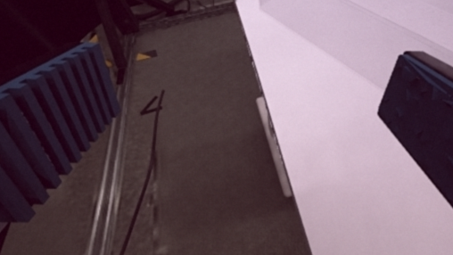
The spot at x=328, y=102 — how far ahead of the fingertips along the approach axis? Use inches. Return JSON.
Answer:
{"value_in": 5.1}
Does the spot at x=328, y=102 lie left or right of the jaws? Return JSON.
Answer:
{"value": "right"}
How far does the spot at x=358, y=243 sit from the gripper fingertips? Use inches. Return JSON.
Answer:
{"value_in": 6.5}
